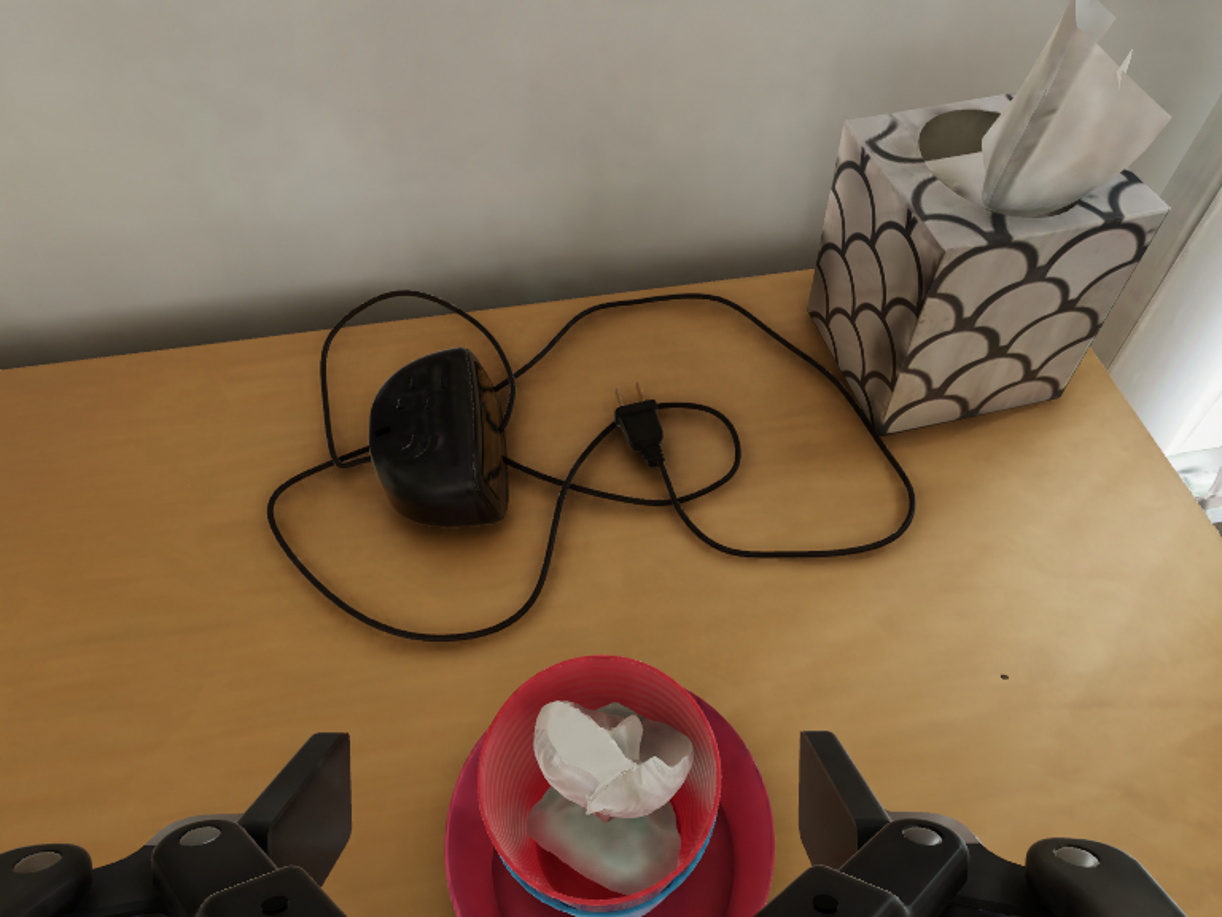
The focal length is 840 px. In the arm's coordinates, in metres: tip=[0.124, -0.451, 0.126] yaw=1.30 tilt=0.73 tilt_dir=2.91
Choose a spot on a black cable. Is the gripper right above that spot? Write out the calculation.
Black cable: pixel (642, 425)
Where the gripper would land: (601, 867)
Offset right in the image ≈ 0.017 m
Offset up in the image ≈ 0.234 m
Image right, in the arm's axes = (cos(yaw), sin(yaw)) = (cos(1.30), sin(1.30)) = (0.267, 0.964)
Image up, in the arm's axes = (-sin(yaw), cos(yaw)) = (-0.964, 0.267)
Move = offset right * image right + offset up * image up = 0.017 * (0.267, 0.964) + 0.234 * (-0.964, 0.267) = (-0.221, 0.079) m
Goal = tip + move = (0.124, -0.451) + (-0.221, 0.079) = (-0.097, -0.372) m
Length of the move = sqrt((-0.221)^2 + 0.079^2) = 0.235 m
Lined up (within 0.02 m)? 0.235 >= 0.02, so no
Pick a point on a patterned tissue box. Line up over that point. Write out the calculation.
Patterned tissue box: pixel (926, 258)
Where the gripper would land: (601, 867)
Offset right in the image ≈ 0.147 m
Offset up in the image ≈ 0.244 m
Image right, in the arm's axes = (cos(yaw), sin(yaw)) = (cos(1.30), sin(1.30)) = (0.267, 0.964)
Image up, in the arm's axes = (-sin(yaw), cos(yaw)) = (-0.964, 0.267)
Move = offset right * image right + offset up * image up = 0.147 * (0.267, 0.964) + 0.244 * (-0.964, 0.267) = (-0.196, 0.207) m
Goal = tip + move = (0.124, -0.451) + (-0.196, 0.207) = (-0.072, -0.244) m
Length of the move = sqrt((-0.196)^2 + 0.207^2) = 0.285 m
Lined up before moving (within 0.02 m)? 0.285 >= 0.02, so no
